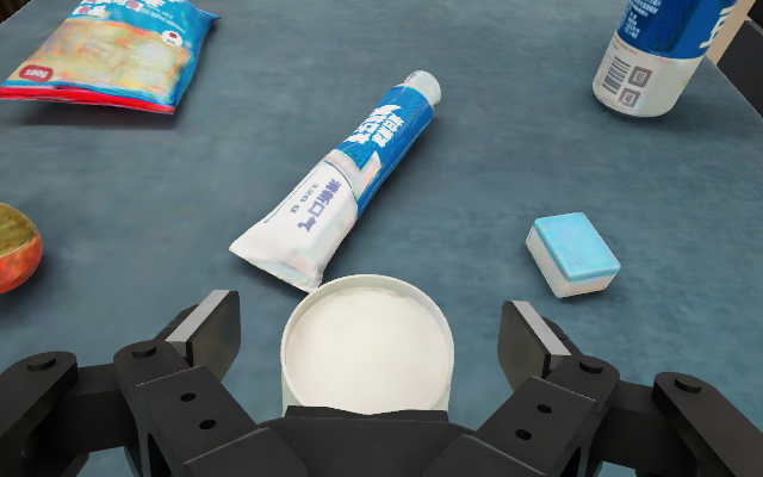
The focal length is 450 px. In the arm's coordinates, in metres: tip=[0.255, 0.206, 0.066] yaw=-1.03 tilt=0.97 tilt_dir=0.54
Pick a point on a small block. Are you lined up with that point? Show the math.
Small block: pixel (570, 242)
Spot straight below the gripper: (367, 398)
Gap right in the picture ≈ 0.109 m
Gap up in the picture ≈ 0.083 m
Picture right, in the arm's axes = (cos(yaw), sin(yaw)) = (cos(-1.03), sin(-1.03)) = (0.515, -0.857)
Picture up, in the arm's axes = (-sin(yaw), cos(yaw)) = (0.857, 0.515)
Move = gap right × picture right + gap up × picture up = 0.109 × (0.515, -0.857) + 0.083 × (0.857, 0.515) = (0.127, -0.051) m
Target = tip + move = (0.255, 0.206) + (0.127, -0.051) = (0.382, 0.155) m
Length of the move = √(0.127² + (-0.051)²) = 0.137 m
Lined up (within 0.02 m)? 0.137 ≥ 0.02, so no
